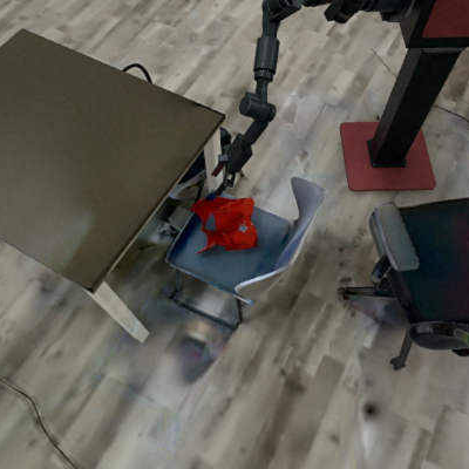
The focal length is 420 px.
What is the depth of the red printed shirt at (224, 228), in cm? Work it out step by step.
True size ≈ 20.9 cm
Edge pixels: (221, 197), (226, 250)
Apparent size = sqrt((226 - 221)^2 + (250 - 197)^2) = 53 px
Depth = focal length * true size / apparent size = 420 * 20.9 / 53 = 165.6 cm
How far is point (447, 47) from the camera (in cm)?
164.9
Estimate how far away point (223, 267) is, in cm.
165.1
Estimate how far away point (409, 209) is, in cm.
169.2
